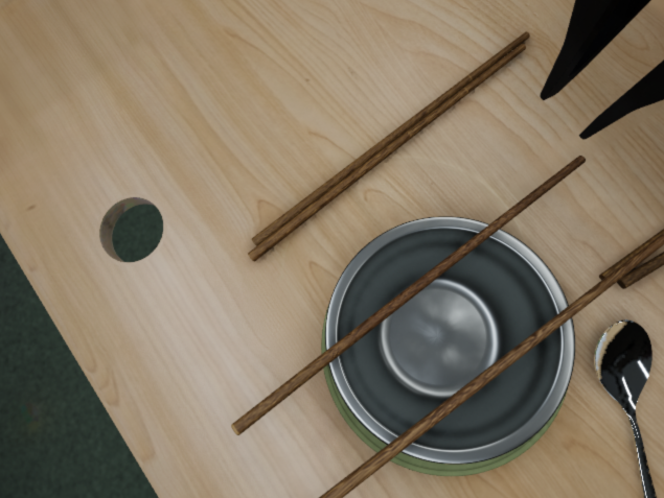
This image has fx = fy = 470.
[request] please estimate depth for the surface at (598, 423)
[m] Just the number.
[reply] 0.293
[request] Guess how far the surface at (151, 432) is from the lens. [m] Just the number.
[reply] 0.322
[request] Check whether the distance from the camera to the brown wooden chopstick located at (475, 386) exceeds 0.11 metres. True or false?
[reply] true
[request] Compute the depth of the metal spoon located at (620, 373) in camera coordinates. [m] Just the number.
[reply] 0.295
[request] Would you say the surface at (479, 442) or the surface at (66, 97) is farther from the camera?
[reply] surface at (66, 97)
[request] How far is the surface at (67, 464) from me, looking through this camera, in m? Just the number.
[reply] 0.970
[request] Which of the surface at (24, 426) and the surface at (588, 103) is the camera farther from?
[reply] surface at (24, 426)
